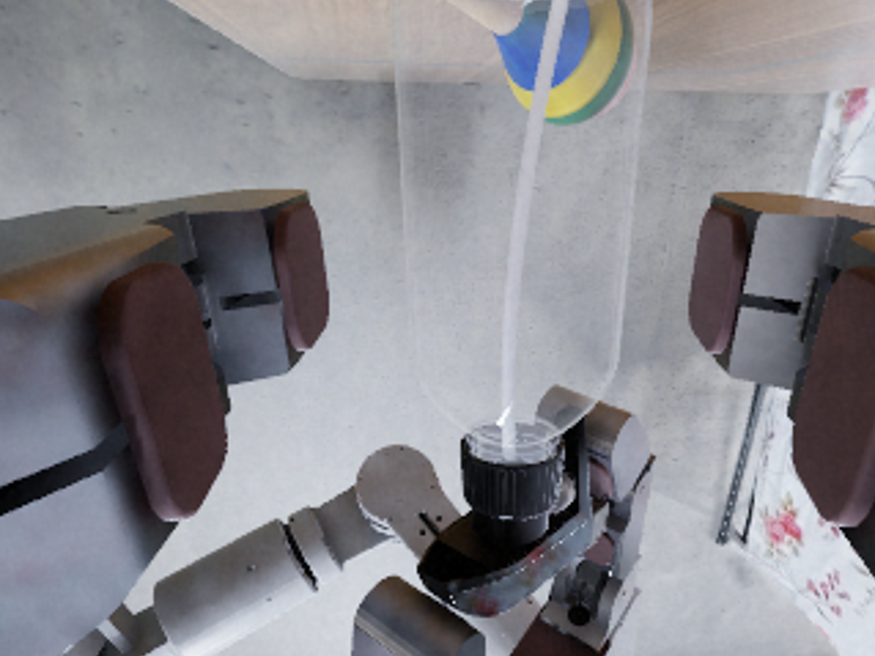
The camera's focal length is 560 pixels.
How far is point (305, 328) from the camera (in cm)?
12.2
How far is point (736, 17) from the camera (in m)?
0.331
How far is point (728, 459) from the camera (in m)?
1.185
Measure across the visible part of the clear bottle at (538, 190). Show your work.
Actual span ≈ 5.6 cm
Edge pixels: (401, 190), (636, 190)
Apparent span = 636 - 401 = 235 px
